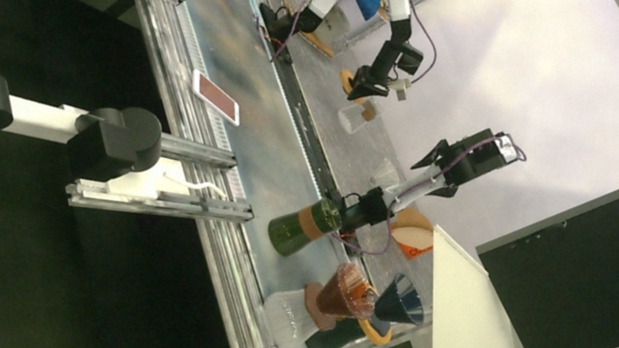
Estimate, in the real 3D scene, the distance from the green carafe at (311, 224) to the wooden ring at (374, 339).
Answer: I get 0.25 m.
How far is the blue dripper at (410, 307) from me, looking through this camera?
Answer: Maybe 1.12 m.
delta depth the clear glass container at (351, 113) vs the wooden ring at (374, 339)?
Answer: Around 0.84 m deeper.
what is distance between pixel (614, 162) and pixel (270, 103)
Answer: My estimate is 1.24 m.
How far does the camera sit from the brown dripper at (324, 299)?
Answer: The camera is 1.01 m from the brown dripper at (324, 299).
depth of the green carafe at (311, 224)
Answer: Maybe 1.16 m.
